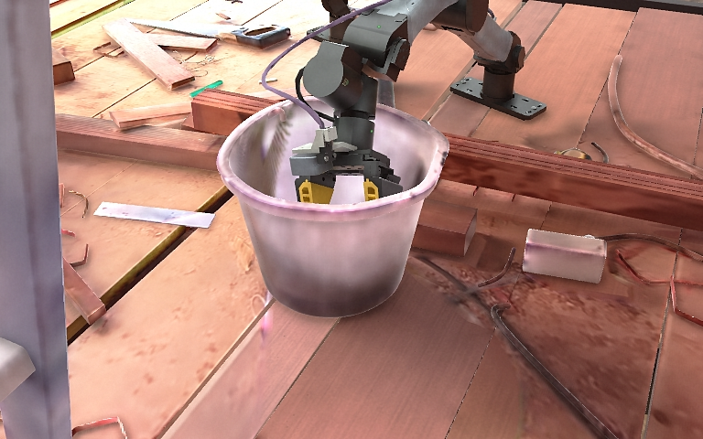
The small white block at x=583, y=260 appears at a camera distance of thirty-eight inches.
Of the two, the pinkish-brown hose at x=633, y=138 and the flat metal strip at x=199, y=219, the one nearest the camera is the flat metal strip.
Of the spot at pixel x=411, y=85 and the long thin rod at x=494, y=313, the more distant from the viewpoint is the spot at pixel x=411, y=85.
